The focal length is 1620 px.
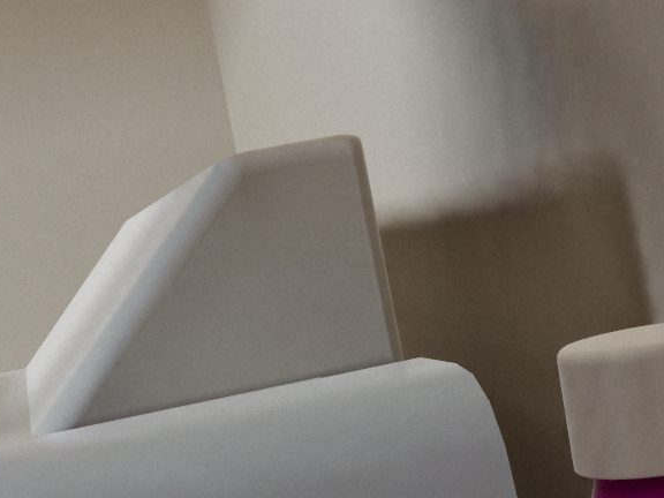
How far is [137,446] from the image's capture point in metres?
0.46

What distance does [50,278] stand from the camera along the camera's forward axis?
1521mm

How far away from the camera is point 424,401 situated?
0.47 metres

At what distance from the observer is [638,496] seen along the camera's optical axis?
25.2 centimetres

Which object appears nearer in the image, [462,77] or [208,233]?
[208,233]

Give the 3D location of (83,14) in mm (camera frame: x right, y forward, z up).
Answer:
(-235, 1533, 222)

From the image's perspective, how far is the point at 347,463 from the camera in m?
0.46

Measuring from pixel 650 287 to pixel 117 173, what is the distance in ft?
3.25

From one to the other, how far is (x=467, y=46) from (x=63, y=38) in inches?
32.72

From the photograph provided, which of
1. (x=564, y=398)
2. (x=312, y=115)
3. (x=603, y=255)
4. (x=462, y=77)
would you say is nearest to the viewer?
(x=564, y=398)

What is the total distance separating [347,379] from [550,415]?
0.26 m

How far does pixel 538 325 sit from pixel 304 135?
1.606ft

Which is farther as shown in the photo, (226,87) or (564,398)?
(226,87)

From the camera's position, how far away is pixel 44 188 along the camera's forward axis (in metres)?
1.52

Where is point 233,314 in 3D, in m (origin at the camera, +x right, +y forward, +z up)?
(-0.033, 0.548, -0.022)

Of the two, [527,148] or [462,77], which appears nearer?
[527,148]

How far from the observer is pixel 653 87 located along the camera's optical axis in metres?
0.57

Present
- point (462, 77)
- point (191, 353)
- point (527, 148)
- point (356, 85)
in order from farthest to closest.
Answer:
point (356, 85) → point (462, 77) → point (527, 148) → point (191, 353)

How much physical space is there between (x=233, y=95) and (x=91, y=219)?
179mm

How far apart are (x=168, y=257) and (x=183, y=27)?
3.378ft

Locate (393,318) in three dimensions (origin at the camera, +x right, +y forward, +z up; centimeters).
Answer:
(2.1, 56.3, -2.4)

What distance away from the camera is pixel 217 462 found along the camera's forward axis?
0.46 m

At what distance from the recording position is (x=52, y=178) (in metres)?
1.52
